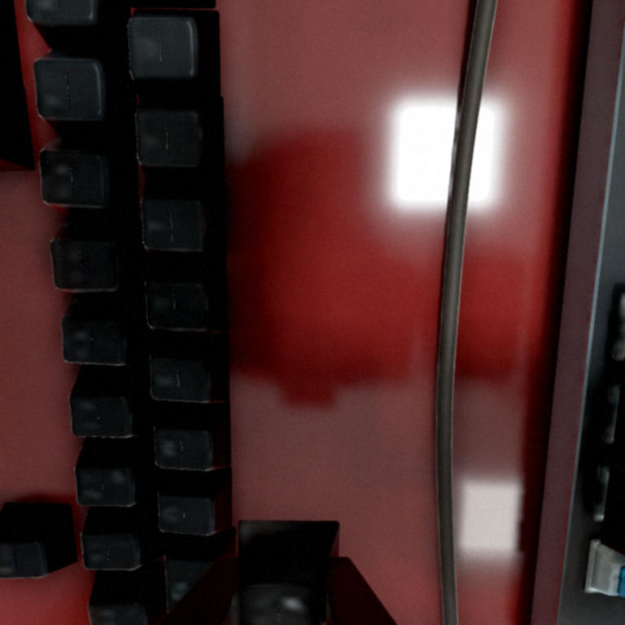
How far away does the black keycap at [72, 168] sit from the point where this was shot?
(A) 6.9 in
(B) 5.0 in
(C) 13.6 in
(D) 9.7 in

(B) 5.0 in

What would it take, sideways and vertically, for the arm to point at the black keycap at [72, 168]?
(A) right: 1.8 in, down: 2.8 in
(B) left: 1.8 in, up: 2.8 in
(C) left: 1.8 in, down: 2.8 in
(D) right: 1.8 in, up: 2.8 in

(B) left: 1.8 in, up: 2.8 in

